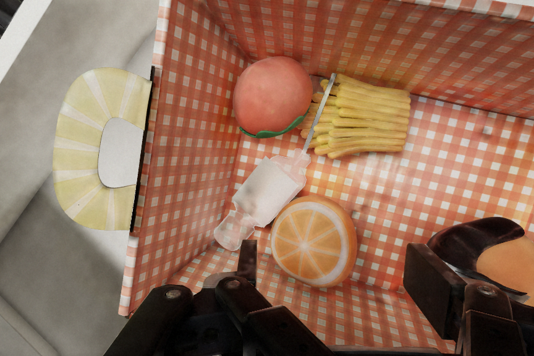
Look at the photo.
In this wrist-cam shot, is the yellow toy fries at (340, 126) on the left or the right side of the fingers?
Right, I think.
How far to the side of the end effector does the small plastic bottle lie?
Roughly 1.6 cm left for the small plastic bottle.
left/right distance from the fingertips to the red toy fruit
2.7 cm left, approximately.
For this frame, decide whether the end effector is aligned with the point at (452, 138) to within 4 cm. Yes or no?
no
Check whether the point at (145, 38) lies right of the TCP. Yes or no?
no
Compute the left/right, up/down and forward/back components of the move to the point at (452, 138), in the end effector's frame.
The hand-frame displacement from the fingertips to the point at (452, 138) is 9.1 cm right, 4.6 cm up and 7.8 cm forward.
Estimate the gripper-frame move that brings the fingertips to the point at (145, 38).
It's 12.0 cm left, 11.5 cm up and 12.8 cm forward in the gripper's frame.
